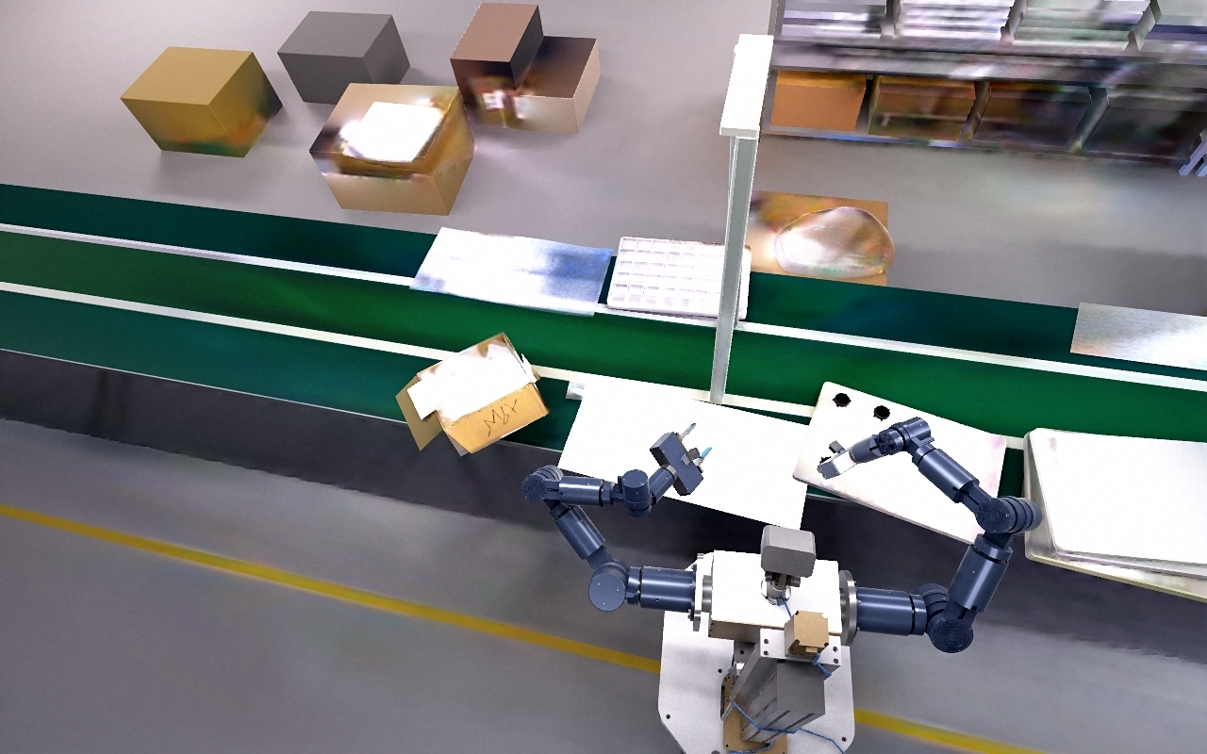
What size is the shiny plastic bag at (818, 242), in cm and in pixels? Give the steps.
Real size ≈ 43.6 cm
Opposite edges: (773, 242), (891, 242)
Size in the image = 891 − 773 = 118 px
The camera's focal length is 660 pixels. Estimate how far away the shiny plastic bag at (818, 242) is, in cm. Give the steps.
Distance = focal length × real size ÷ size in the image = 660 × 43.6 ÷ 118 = 243.9 cm
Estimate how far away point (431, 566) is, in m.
2.556
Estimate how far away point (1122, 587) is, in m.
2.295
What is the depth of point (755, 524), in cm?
253.0
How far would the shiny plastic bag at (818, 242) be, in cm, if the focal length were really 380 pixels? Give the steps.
Distance = focal length × real size ÷ size in the image = 380 × 43.6 ÷ 118 = 140.4 cm
